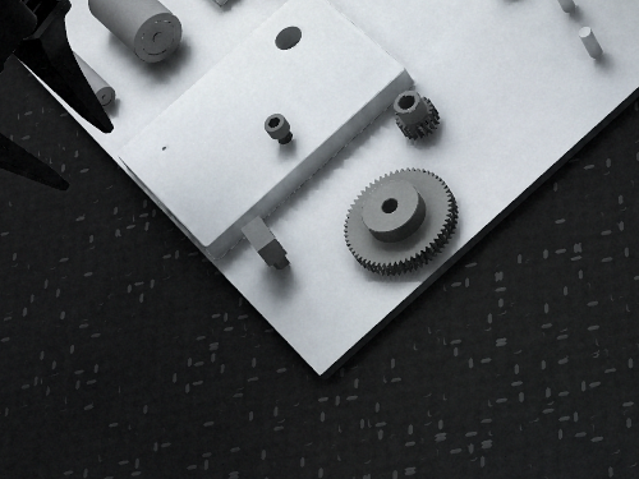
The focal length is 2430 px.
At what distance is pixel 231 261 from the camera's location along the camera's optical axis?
1.347 m

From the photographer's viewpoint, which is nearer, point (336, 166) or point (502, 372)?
point (502, 372)

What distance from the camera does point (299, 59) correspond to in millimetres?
1391

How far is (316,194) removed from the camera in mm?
1348

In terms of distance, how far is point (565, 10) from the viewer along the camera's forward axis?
1342mm

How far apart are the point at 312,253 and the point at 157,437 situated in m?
0.130

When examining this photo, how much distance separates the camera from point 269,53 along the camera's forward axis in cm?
140.5

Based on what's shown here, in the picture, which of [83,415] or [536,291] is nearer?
[536,291]

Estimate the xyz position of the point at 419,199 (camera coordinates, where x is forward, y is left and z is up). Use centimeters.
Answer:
(128.9, -5.3, 2.1)

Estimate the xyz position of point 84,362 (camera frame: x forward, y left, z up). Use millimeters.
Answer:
(1362, 131, -69)

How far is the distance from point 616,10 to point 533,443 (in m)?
0.264

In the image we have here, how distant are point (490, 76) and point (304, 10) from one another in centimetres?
13.1

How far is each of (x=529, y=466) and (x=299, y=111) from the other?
0.904 feet

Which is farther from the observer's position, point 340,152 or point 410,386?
point 340,152

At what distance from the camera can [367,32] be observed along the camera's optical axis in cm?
140.0

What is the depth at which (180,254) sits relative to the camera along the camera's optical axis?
1376mm

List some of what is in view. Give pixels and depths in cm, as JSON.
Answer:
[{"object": "small bolt", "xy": [274, 127], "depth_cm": 135.6}, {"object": "small grey block", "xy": [265, 248], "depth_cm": 130.9}, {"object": "large grey gear", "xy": [399, 235], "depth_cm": 128.8}, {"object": "small grey gear", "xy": [412, 109], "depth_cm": 132.4}, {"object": "thick grey cylinder", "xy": [150, 44], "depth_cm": 144.6}]

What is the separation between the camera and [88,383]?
1.352 meters
